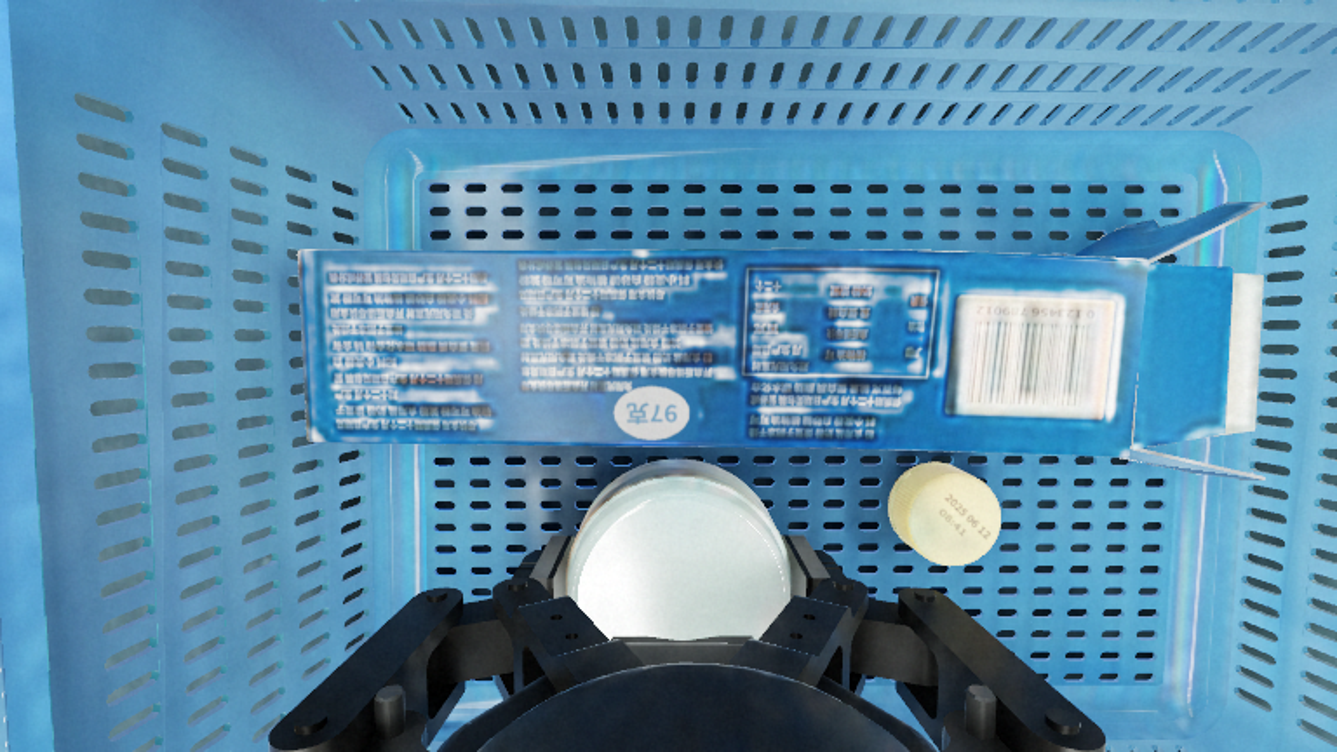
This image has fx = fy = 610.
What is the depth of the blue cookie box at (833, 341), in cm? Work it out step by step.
Real size ≈ 23.7 cm
Edge pixels: (301, 341), (1259, 341)
Size in the image = 1259 - 301 = 958 px
Depth = focal length * real size / size in the image = 610 * 23.7 / 958 = 15.1 cm
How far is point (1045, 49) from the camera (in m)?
0.157
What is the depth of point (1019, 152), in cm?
19.9
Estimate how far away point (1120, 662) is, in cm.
21.2
